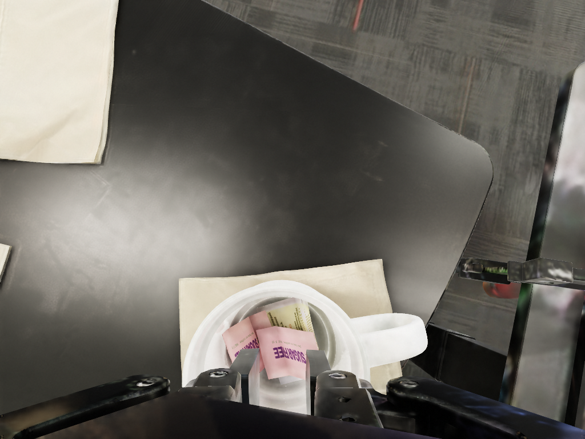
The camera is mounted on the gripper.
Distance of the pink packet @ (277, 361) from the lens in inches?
10.1

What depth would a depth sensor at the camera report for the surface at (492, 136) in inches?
52.9

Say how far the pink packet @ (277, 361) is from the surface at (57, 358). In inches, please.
6.8

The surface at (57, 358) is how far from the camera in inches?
11.4

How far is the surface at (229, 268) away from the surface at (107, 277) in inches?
3.8

